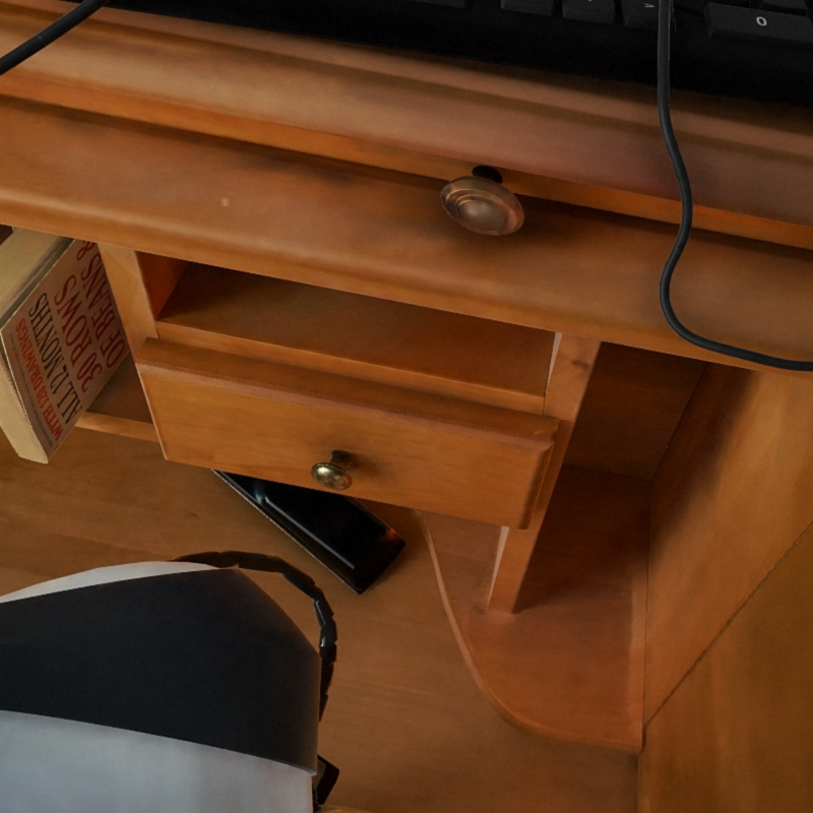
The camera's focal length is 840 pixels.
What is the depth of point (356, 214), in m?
0.283
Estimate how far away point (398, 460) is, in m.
0.432
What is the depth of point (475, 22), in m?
0.248
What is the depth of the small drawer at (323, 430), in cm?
42.3
